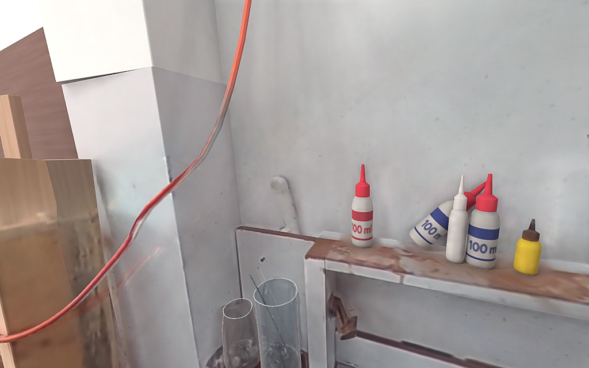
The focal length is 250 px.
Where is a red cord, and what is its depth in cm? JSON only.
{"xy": [88, 289], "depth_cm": 35.7}
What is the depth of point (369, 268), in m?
0.405
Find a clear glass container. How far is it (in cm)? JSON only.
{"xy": [269, 302], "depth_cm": 50.8}
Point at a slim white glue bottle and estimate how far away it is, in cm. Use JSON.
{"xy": [457, 217], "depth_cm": 38.0}
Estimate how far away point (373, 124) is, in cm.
45.8
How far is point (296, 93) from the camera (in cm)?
50.2
